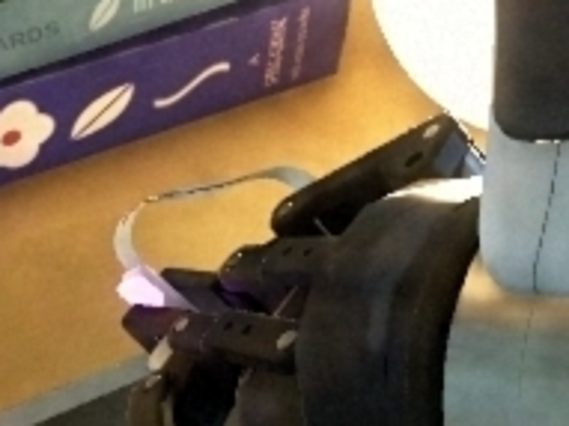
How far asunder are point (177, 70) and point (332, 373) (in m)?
0.27

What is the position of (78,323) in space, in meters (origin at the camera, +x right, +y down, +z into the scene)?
(-0.072, 0.039, 0.476)

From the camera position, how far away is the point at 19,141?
493 millimetres

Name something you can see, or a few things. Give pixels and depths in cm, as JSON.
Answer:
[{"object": "purple book", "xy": [156, 67], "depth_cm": 49.8}]

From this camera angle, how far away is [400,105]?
1.817 ft

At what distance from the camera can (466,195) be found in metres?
0.25

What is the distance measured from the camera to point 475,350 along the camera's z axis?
0.21 m

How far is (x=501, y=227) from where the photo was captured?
21.0 centimetres

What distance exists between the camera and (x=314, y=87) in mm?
556

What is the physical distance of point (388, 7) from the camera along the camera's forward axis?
528 millimetres

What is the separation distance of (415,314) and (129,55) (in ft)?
0.90

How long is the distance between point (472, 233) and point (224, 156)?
30.2cm

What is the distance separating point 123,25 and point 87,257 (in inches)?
3.35

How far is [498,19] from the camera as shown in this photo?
0.708 ft

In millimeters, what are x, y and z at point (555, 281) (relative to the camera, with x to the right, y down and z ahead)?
(40, 10, 197)
